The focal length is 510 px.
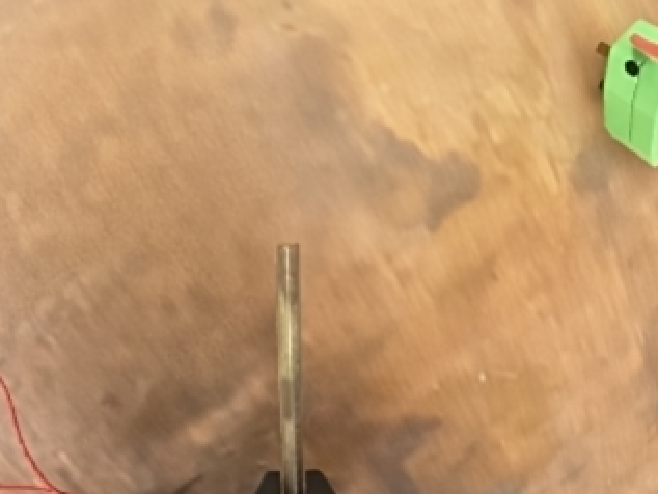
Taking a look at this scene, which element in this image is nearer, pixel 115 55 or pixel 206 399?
pixel 115 55

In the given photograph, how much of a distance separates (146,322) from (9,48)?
0.106 metres

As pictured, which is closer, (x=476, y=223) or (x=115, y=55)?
(x=115, y=55)

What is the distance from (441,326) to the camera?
170 millimetres

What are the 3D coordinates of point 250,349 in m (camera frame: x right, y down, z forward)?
(-0.026, 0.034, 0.164)

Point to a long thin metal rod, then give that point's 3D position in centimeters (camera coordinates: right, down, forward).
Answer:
(289,266), at (-0.6, 0.3, 8.3)

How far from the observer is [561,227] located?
6.66 inches

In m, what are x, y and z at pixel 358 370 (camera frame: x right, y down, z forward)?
(0.010, 0.042, 0.170)

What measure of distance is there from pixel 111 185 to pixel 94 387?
70 mm

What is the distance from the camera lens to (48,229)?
0.150 meters

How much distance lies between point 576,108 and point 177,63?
0.133 m

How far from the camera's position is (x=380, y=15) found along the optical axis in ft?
0.496

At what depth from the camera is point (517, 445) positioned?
183 mm

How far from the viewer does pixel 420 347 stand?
17.1 centimetres

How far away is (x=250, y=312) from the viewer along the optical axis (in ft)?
0.532

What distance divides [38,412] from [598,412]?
22.4 cm

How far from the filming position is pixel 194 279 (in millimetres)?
158
